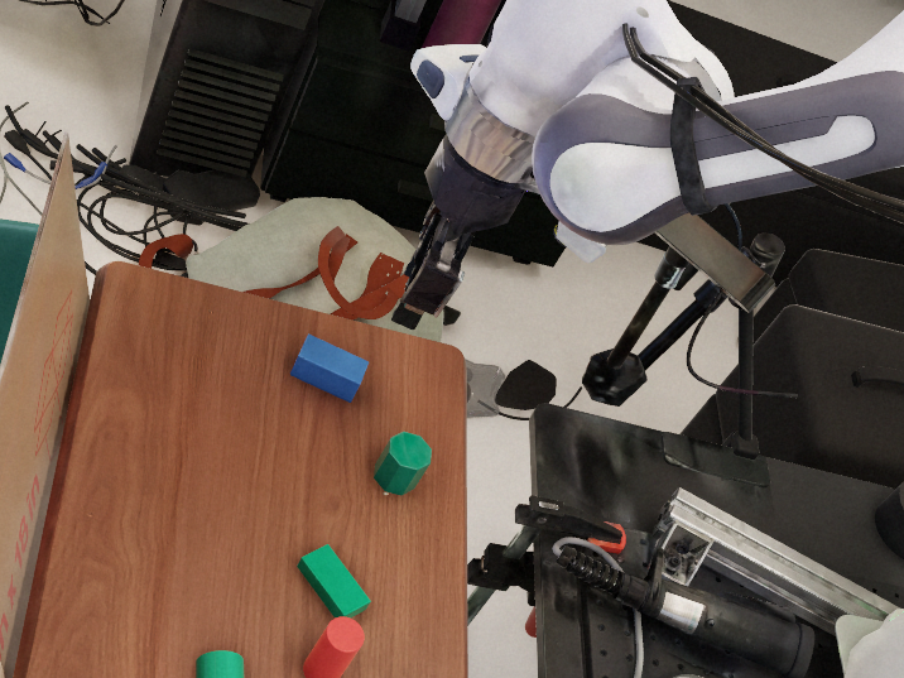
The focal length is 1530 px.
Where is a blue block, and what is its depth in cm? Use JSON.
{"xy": [341, 364], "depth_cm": 134.0}
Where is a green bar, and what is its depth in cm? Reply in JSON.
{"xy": [344, 595], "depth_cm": 121.6}
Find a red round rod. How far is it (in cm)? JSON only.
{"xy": [344, 630], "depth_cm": 114.2}
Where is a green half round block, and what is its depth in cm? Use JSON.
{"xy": [210, 669], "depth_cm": 113.3}
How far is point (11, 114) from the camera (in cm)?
242.5
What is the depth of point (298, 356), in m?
1.33
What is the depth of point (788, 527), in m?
1.53
